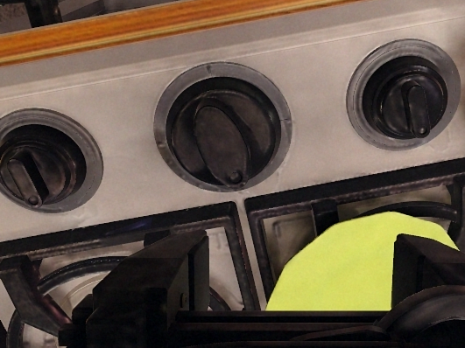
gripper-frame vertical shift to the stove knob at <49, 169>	Up by 0.024m.
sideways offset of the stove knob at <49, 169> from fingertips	Left by 0.099m.
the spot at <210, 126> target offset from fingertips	Left by 0.032m, then up by 0.042m, then forward by 0.048m.
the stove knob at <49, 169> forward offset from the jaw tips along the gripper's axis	0.057m.
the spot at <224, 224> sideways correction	Left by 0.030m.
